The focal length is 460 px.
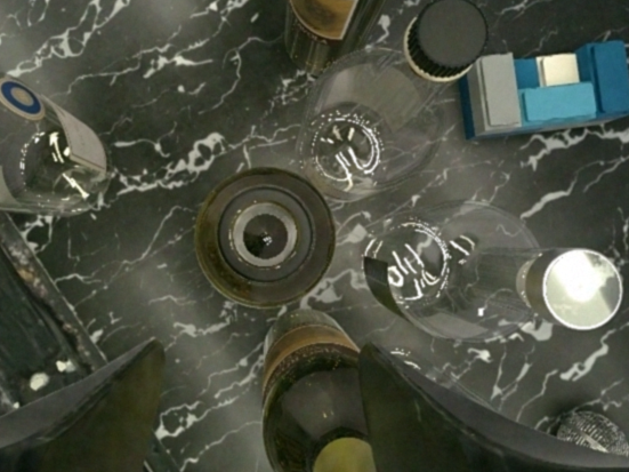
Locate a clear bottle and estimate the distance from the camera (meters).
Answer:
(481, 269), 0.253 meters

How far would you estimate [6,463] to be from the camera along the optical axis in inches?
2.48

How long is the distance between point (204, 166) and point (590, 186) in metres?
0.359

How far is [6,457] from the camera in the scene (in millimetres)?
63

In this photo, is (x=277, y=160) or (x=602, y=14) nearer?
(x=277, y=160)

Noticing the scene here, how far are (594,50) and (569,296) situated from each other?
0.309 metres

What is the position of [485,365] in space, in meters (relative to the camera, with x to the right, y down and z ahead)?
(0.155, 0.118, 0.443)

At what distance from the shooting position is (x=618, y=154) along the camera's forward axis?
458 millimetres

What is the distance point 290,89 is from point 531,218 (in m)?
0.253

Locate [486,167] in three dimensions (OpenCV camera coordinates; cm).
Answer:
(15.8, -6.4, 44.5)

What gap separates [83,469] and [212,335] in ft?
1.115

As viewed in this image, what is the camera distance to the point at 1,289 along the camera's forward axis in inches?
15.64

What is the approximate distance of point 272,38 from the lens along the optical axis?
42.5 cm

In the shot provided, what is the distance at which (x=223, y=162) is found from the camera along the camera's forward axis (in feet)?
1.375

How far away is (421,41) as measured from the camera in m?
0.176

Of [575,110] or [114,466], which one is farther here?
[575,110]

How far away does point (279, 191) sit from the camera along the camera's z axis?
0.132 metres

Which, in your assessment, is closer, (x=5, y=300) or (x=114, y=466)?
(x=114, y=466)

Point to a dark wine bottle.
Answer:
(265, 225)
